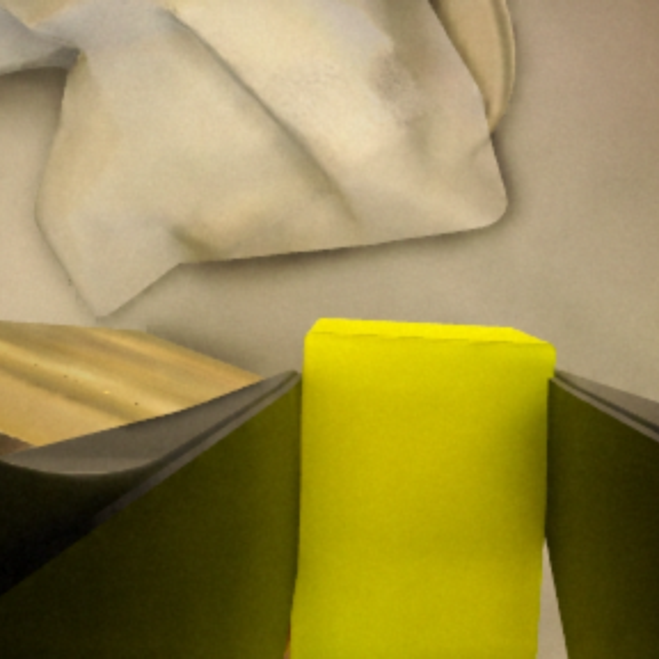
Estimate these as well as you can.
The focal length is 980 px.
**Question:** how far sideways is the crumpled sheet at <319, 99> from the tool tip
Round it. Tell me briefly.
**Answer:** For the crumpled sheet at <319, 99>: 0.03 meters to the left.

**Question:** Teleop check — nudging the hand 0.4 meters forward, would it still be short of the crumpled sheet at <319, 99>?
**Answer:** nope

